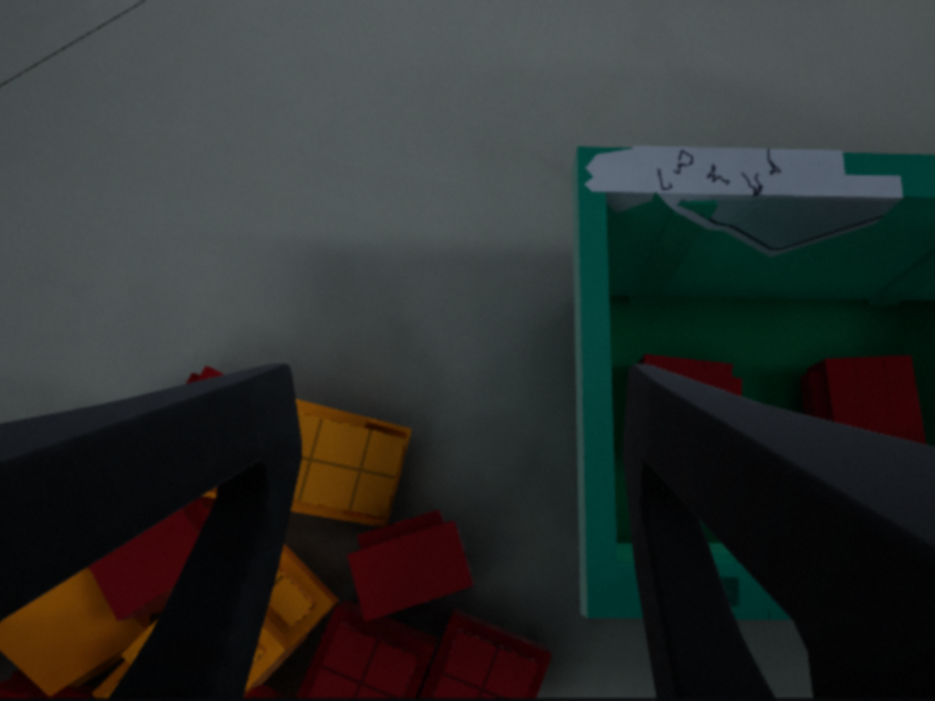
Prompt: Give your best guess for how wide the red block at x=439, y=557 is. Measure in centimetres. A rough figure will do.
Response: ~3 centimetres

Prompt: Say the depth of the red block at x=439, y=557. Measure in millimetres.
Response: ~227 millimetres

